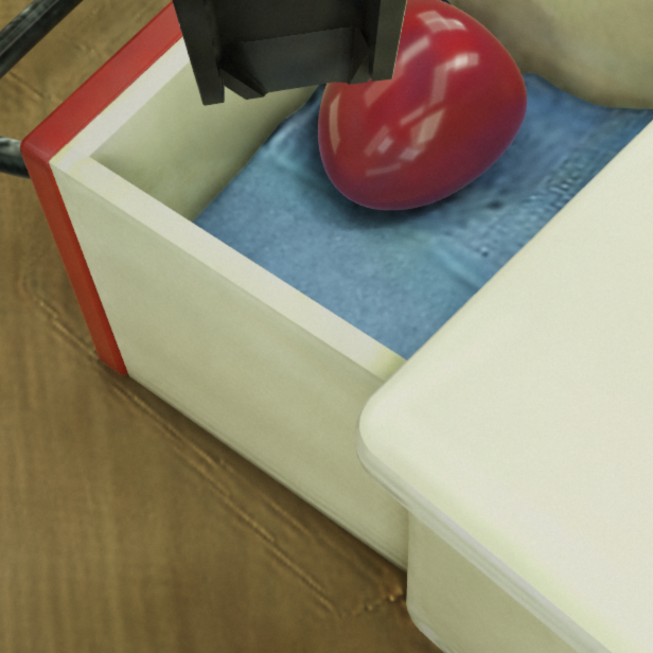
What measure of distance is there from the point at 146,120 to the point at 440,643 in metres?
0.125

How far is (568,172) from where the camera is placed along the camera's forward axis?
28.8cm

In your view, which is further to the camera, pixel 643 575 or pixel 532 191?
pixel 532 191

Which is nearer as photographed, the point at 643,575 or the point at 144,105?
the point at 643,575

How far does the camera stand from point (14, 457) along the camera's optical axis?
30.7 centimetres

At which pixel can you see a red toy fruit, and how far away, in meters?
(464,73), 0.264 meters

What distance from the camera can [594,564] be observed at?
0.599 feet

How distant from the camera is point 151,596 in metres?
0.288

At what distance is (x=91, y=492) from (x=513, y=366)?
0.136 meters

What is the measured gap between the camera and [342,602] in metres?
0.285

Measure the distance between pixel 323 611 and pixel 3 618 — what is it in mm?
71

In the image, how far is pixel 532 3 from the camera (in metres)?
0.287

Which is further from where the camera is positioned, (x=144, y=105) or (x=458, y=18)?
(x=458, y=18)

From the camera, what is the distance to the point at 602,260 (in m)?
0.208

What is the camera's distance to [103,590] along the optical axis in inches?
11.38

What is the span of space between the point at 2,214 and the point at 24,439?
0.067 m

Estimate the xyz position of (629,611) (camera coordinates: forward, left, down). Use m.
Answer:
(0.179, -0.042, 0.039)

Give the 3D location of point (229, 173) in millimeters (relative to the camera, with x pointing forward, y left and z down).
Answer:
(290, 22, -34)
